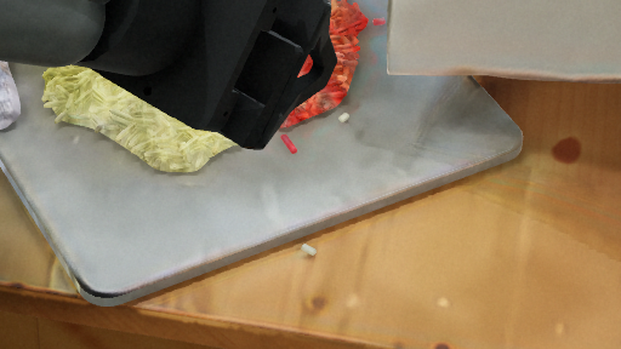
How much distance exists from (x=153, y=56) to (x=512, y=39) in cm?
30.5

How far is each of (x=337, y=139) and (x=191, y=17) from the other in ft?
0.97

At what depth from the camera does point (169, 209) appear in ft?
3.36

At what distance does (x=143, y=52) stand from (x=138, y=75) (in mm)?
30

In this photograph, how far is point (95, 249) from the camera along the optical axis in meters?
1.00

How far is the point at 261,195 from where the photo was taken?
1033 millimetres

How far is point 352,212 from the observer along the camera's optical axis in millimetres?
1031

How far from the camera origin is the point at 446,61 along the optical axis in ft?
3.42

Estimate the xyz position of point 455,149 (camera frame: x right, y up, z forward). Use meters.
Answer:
(0.077, 0.013, 1.063)

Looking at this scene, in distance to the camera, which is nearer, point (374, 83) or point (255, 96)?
point (255, 96)

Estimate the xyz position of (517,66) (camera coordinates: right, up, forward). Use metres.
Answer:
(0.106, 0.056, 1.029)

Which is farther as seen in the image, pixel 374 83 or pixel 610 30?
pixel 374 83

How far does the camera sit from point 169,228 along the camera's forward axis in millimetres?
1013

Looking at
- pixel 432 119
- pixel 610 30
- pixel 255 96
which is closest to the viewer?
pixel 255 96

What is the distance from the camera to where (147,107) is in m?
1.06

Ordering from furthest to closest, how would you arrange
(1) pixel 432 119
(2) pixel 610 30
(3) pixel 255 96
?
1. (1) pixel 432 119
2. (2) pixel 610 30
3. (3) pixel 255 96

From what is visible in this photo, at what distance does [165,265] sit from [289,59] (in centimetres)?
23.1

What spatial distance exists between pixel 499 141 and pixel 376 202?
0.08m

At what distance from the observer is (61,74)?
1.08 m

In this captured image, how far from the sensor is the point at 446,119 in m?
1.08

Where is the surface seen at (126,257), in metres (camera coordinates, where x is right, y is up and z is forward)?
(-0.091, -0.041, 0.997)

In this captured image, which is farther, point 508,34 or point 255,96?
point 508,34

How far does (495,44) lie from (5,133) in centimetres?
26.1
